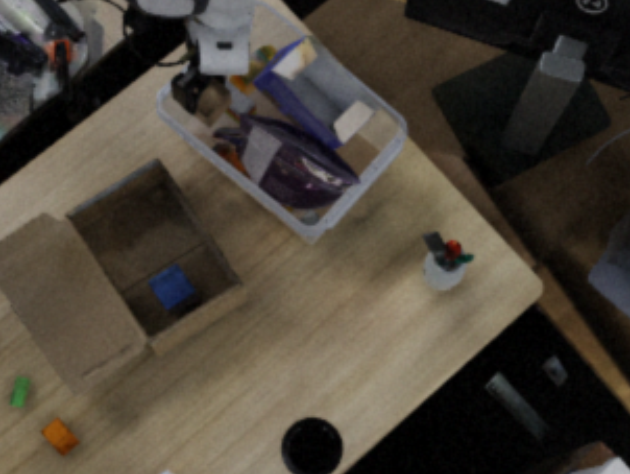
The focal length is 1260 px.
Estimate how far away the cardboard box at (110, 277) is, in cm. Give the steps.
Physical size ≈ 29.4 cm
Edges: (29, 330), (202, 219)
Size in the image = sqrt((202 - 29)^2 + (330 - 219)^2) = 206 px
Depth = focal length * physical size / size in the image = 1260 * 29.4 / 206 = 179.8 cm
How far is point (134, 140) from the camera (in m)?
1.980
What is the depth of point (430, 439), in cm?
280.3
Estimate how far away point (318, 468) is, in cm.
275.9
